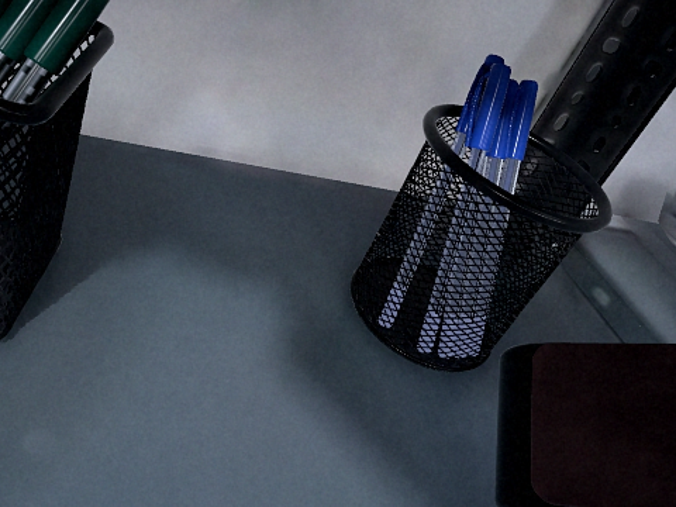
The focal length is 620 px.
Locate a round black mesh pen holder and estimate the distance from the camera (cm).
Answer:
(366, 309), 31.4 cm

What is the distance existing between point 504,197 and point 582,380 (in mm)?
163

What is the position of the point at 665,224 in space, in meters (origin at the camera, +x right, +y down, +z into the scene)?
(0.266, -0.023, 0.502)

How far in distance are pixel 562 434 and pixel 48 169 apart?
185mm

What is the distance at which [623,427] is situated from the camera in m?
0.081

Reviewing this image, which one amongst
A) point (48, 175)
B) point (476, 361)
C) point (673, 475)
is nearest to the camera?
point (673, 475)

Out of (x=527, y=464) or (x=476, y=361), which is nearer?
(x=527, y=464)

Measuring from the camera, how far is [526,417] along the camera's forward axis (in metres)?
0.090

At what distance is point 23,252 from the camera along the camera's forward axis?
210 mm

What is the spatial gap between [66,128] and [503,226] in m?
0.200

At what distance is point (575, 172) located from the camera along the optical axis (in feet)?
0.990

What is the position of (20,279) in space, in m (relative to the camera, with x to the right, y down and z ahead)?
(-0.111, 0.009, 0.218)

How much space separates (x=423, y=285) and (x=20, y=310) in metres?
0.205

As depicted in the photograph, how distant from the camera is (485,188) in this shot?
24.2 cm

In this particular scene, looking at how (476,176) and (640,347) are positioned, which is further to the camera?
(476,176)

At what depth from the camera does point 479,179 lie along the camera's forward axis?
0.796ft

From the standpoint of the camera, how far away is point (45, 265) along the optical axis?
252mm

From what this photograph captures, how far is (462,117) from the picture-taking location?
0.949 feet
